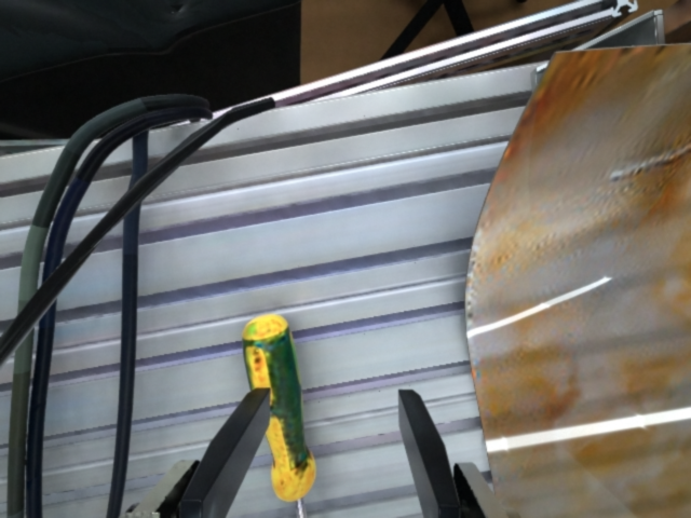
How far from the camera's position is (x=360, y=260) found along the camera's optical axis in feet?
0.531

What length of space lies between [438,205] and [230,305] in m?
0.145

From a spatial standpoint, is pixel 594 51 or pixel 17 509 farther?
pixel 17 509

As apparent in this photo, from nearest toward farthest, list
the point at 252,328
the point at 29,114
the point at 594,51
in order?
the point at 594,51 → the point at 252,328 → the point at 29,114

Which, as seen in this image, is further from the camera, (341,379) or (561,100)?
(341,379)

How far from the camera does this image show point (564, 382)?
15.9 cm

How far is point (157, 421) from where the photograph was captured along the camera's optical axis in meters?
0.168

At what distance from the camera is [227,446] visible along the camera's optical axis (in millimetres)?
73

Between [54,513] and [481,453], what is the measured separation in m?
0.288

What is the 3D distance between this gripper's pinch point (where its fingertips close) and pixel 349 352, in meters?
0.048

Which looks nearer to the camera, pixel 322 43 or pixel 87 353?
pixel 87 353

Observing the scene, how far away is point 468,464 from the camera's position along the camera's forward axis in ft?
0.218

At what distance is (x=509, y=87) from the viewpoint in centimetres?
14.6

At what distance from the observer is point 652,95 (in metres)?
0.094

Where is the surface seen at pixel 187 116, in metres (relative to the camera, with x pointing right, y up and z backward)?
(-0.090, 0.081, -0.138)

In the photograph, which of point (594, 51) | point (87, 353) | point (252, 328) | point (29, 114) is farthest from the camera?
point (29, 114)

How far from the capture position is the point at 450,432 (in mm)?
164

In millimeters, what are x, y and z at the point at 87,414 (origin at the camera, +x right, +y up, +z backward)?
(-167, -101, -157)

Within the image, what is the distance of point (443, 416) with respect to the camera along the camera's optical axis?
0.161 metres

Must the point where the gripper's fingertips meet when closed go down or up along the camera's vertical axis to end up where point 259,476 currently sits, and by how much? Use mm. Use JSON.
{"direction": "down", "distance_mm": 77}

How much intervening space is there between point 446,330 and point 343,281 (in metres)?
0.074

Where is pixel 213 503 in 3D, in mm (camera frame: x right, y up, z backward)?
(-33, -62, -61)

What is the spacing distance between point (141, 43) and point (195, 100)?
232 millimetres

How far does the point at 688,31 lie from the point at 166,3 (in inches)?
16.75

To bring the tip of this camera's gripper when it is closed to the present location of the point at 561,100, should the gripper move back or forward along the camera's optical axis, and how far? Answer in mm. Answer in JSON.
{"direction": "back", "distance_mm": 24}

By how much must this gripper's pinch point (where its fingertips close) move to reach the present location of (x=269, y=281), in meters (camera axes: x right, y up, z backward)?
(-0.047, 0.054, -0.052)

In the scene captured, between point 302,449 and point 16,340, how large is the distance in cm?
13.5
